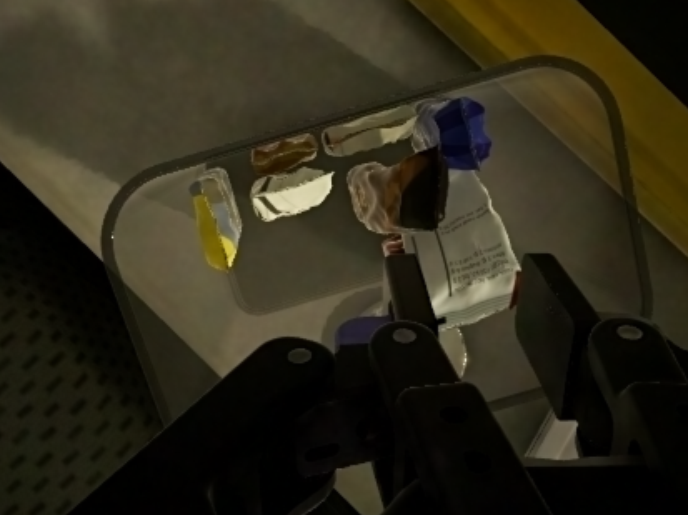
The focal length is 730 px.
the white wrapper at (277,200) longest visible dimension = 3 cm.
